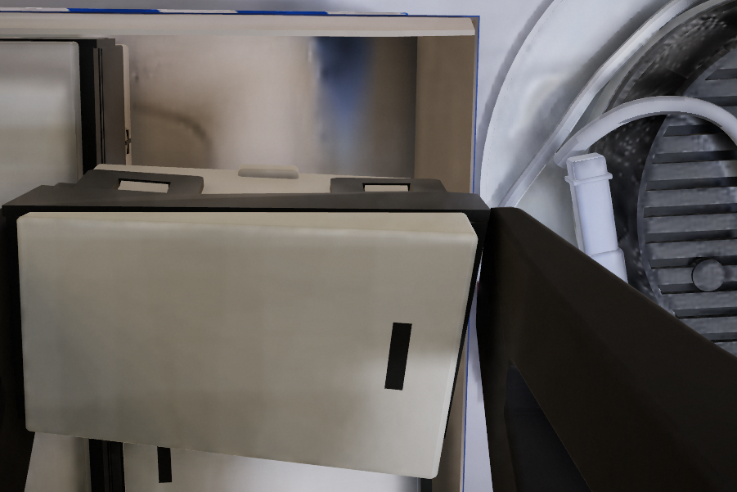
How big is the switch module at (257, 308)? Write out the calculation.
Actual size ~ 3.7 cm
Edge pixels: (8, 278), (466, 333)
Apparent size = sqrt((466 - 8)**2 + (333 - 278)**2) = 461 px
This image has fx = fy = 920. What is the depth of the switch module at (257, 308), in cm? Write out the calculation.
Depth = focal length * actual size / apparent size = 920 * 3.7 / 461 = 7.4 cm
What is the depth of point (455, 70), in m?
0.123
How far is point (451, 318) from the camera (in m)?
0.073
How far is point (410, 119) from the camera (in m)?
0.150
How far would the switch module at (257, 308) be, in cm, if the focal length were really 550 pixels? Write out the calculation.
Depth = focal length * actual size / apparent size = 550 * 3.7 / 461 = 4.4 cm
